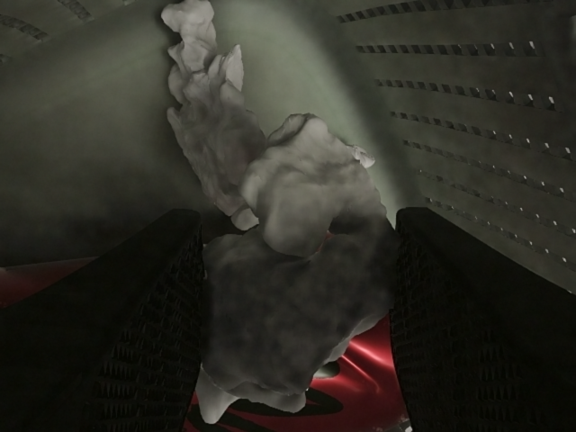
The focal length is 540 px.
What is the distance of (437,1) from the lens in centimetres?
10.1

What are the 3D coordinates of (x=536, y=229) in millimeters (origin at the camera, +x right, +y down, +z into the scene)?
(57, 3, 123)

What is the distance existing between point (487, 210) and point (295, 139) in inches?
3.18

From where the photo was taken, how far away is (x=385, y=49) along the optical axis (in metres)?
0.132

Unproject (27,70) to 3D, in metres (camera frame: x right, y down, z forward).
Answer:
(-0.065, -0.036, 0.134)

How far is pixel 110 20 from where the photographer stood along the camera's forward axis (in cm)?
13.2

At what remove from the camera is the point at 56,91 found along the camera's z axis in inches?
5.46

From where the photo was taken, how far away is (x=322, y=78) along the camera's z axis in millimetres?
154

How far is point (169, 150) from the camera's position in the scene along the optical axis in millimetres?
149

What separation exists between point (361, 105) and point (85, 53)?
7.7cm

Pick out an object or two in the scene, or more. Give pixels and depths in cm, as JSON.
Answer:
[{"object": "white waste paper", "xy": [268, 337], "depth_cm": 7.5}]

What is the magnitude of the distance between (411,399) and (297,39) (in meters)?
0.106

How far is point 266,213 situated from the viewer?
64 millimetres

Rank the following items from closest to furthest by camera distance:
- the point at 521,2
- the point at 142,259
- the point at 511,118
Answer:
the point at 142,259 < the point at 521,2 < the point at 511,118

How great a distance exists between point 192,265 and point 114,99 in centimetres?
8.3

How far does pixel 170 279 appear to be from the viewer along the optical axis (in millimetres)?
66

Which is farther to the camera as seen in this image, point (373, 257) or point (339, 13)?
point (339, 13)

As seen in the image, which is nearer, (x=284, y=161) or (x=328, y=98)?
(x=284, y=161)
